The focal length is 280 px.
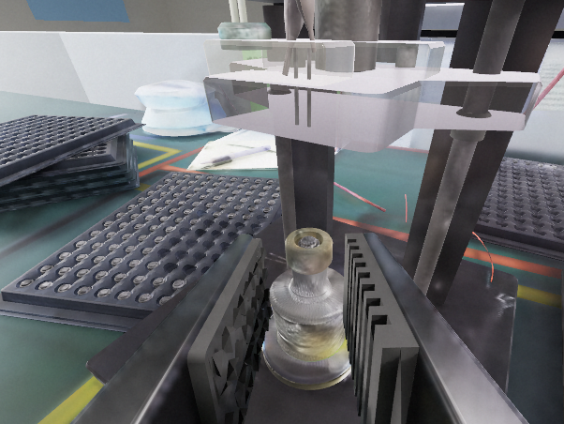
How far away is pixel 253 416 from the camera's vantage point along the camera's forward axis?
5.13 inches

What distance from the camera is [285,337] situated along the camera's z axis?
13.7 centimetres

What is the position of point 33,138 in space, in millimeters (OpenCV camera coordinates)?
(-339, -88, 486)

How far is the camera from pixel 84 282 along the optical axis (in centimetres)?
26.3

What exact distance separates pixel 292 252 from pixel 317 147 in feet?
0.315

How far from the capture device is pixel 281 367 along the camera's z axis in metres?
0.139

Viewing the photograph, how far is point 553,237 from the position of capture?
253 millimetres

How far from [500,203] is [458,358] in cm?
40.7

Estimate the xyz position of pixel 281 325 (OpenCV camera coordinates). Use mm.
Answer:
(2, 59, 134)

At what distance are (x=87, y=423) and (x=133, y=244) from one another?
316 millimetres

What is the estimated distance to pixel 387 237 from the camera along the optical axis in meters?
0.253

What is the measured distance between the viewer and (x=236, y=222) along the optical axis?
1.082 feet

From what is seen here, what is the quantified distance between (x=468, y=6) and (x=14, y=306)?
14.30 inches

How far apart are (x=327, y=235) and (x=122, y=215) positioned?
0.311 m

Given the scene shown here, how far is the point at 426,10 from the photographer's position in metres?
0.447

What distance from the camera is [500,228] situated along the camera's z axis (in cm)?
27.6

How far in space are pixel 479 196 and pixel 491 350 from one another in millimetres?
94

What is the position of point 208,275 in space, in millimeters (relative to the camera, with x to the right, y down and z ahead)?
(-11, 12, 48)
